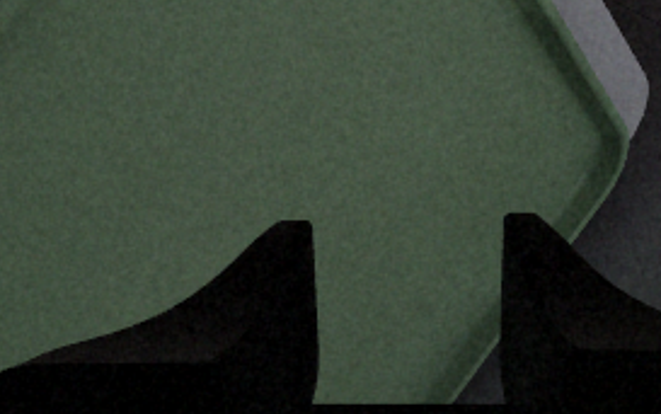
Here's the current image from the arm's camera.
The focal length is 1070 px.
how far is the surface at (642, 216) from the surface at (42, 56) in real life
About 15.7 inches.
How far apart are the surface at (533, 129) and the surface at (47, 156) in real space, point to point?
That's roughly 10.3 inches.
Quick one: depth of the surface at (42, 342)?
Maybe 14.8 inches.
Tell me the distance between the camera and the surface at (107, 407).
Estimated at 4.0 inches.
Which is closest to the camera between the surface at (533, 129) and the surface at (47, 156)?
The surface at (47, 156) is closest.
